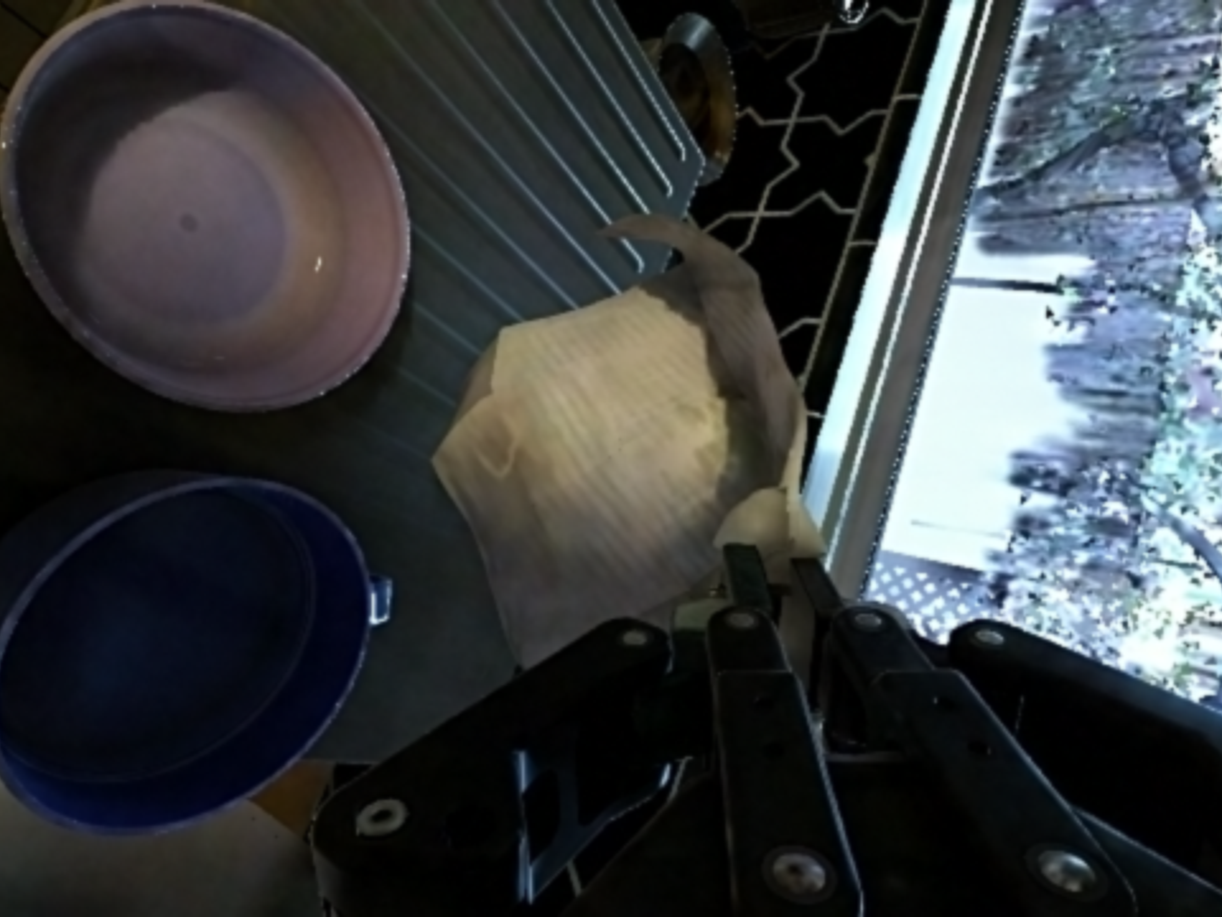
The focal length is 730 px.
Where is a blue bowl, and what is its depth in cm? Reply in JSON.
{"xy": [235, 658], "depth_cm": 25.7}
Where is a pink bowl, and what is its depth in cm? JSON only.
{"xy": [156, 212], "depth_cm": 23.3}
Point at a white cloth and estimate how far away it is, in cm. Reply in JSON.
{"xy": [647, 368], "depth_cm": 27.6}
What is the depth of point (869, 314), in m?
0.597
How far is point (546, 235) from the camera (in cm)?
38.6
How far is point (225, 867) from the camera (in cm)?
41.1
